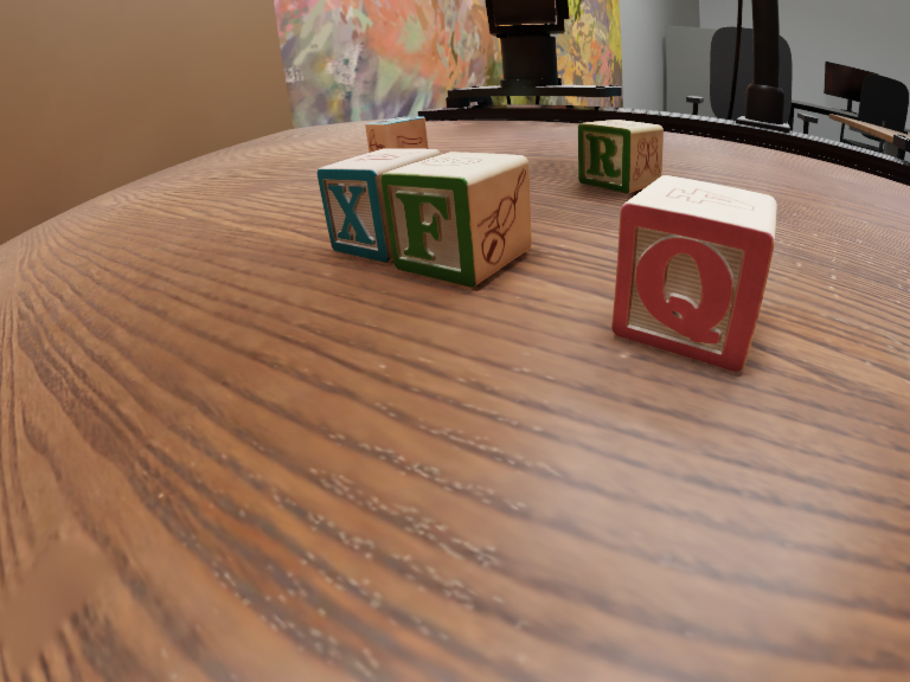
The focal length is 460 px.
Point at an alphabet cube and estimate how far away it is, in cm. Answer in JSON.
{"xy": [461, 204], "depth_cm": 10.8}
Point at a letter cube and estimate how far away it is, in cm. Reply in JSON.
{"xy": [634, 161], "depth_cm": 18.0}
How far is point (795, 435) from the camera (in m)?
0.07
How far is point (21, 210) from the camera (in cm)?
45.7
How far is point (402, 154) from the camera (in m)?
0.14
